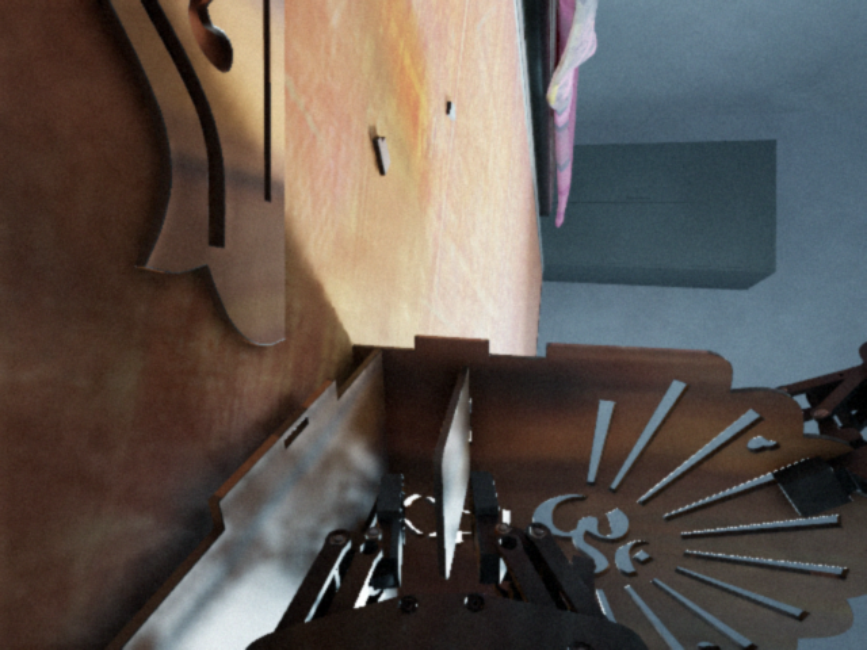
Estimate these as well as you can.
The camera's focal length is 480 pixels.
<question>how to center the jaws on the spot at 381,195? left or right, up or down, how much
In cm, please.</question>
<answer>2.5 centimeters left; 9.4 centimeters up</answer>
<question>Should the TCP slide left or right to align with the spot at 245,39?</question>
<answer>left</answer>
<question>move needed by the fingertips to reach the spot at 445,393, gripper frame
In cm, please.</question>
<answer>0.5 centimeters right; 1.5 centimeters up; 4.9 centimeters forward</answer>
<question>how far do the fingers have to go forward to get to the spot at 381,195
In cm, please.</question>
<answer>10.6 centimeters</answer>
<question>how far ahead along the gripper direction is the spot at 245,39
In cm, please.</question>
<answer>1.0 centimeters</answer>
<question>In this wrist-cam shot, should you move up or down to point straight at the spot at 245,39?</question>
<answer>up</answer>
